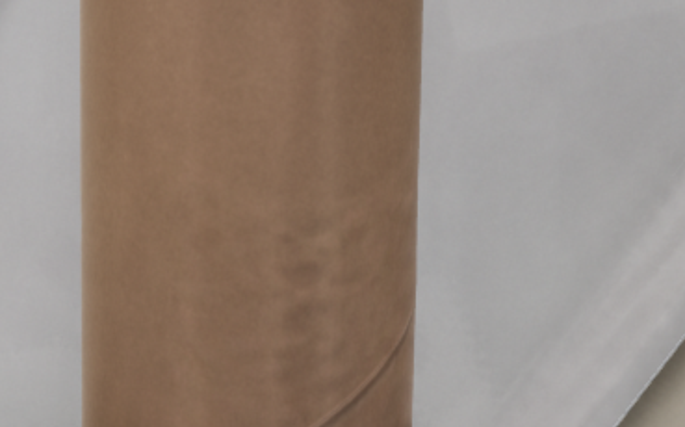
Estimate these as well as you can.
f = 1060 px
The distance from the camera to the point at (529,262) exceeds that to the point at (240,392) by 124 millimetres.
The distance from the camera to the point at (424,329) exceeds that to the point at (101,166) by 120 millimetres.
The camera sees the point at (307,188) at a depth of 137 millimetres.
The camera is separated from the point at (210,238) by 135 millimetres.
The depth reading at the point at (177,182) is 136 millimetres.
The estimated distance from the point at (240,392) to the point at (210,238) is 20 millimetres.
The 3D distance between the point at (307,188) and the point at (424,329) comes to 133 millimetres.
